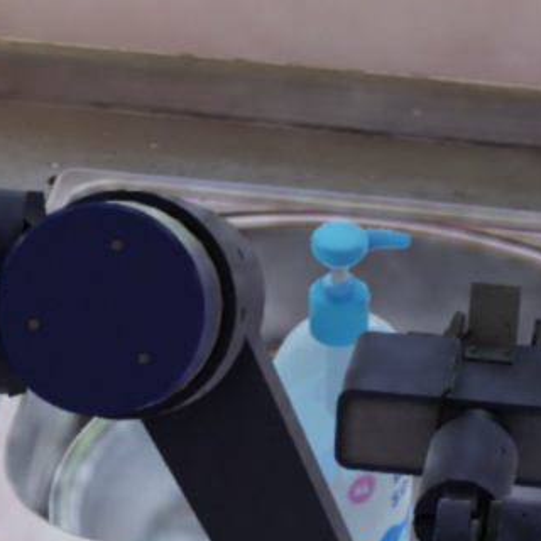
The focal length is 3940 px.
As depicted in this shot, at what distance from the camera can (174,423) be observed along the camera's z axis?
165.5 cm

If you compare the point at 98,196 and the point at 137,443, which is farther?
the point at 137,443

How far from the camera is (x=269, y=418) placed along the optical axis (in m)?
1.650

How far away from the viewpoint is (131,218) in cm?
153.3

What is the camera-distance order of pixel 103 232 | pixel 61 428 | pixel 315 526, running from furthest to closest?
1. pixel 61 428
2. pixel 315 526
3. pixel 103 232

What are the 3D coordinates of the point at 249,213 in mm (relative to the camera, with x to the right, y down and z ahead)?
(-13, -36, 2509)

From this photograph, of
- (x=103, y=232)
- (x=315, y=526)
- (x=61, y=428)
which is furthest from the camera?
(x=61, y=428)

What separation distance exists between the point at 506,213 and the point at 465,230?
0.031 m

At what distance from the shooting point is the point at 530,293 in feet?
8.122

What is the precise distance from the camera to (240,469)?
1652 mm

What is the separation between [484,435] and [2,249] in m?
0.509

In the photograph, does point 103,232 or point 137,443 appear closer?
point 103,232

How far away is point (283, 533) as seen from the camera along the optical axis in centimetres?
165.0

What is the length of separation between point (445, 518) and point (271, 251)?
59.8cm

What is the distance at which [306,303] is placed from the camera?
8.297 ft

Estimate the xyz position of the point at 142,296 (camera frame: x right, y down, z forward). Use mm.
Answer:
(-50, 10, 1533)

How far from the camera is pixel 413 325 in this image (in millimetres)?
2525

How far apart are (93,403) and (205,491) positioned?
5.16 inches

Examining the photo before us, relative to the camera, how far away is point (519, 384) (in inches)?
82.20

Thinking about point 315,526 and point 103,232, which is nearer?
point 103,232

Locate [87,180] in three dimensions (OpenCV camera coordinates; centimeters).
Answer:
(-11.8, -5.8, 253.8)

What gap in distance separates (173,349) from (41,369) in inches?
2.09

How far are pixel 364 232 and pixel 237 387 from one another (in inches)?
25.49
